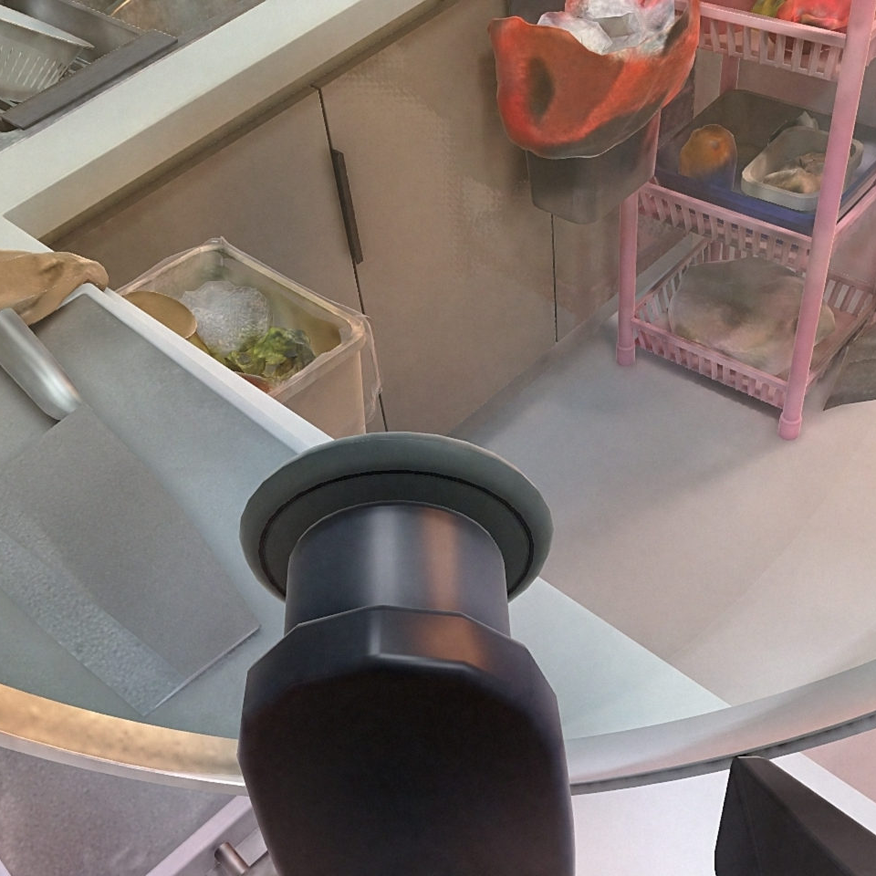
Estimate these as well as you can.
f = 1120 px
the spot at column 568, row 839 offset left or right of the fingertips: Right 1.1 in
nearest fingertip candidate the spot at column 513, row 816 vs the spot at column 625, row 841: The spot at column 513, row 816
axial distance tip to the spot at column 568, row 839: 1.0 in
